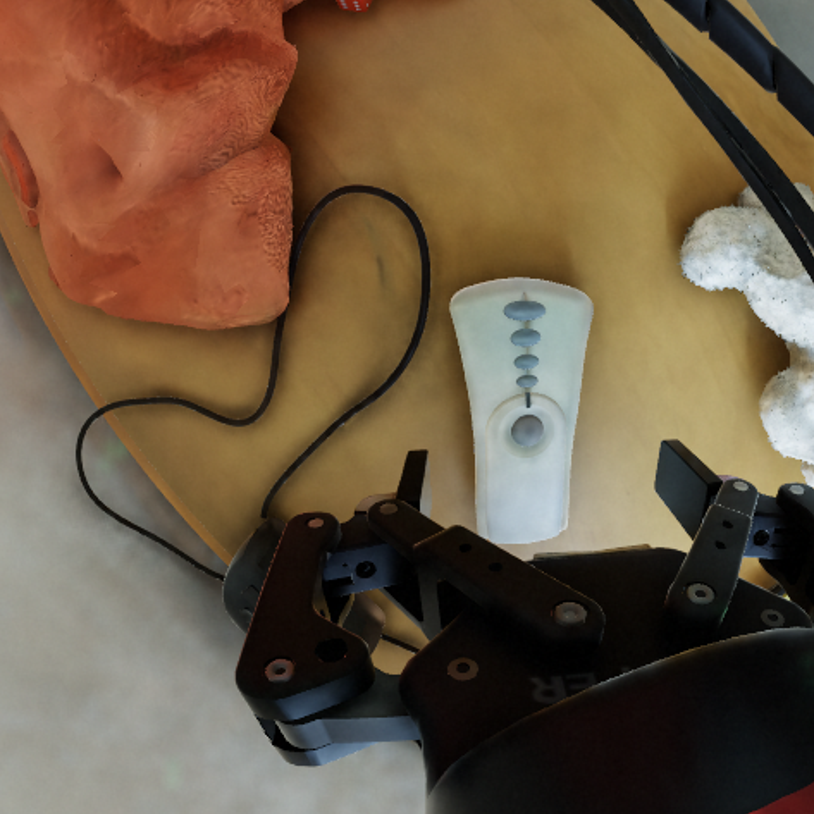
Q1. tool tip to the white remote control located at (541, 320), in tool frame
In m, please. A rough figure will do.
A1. right: 0.00 / up: 0.05 / forward: 0.03

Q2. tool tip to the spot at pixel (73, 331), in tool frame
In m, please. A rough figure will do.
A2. left: 0.27 / up: 0.05 / forward: 0.06

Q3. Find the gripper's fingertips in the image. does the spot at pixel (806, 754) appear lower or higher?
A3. lower

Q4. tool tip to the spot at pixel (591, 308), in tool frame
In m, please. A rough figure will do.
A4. right: 0.03 / up: 0.05 / forward: 0.03

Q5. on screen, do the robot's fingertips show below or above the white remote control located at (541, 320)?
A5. below

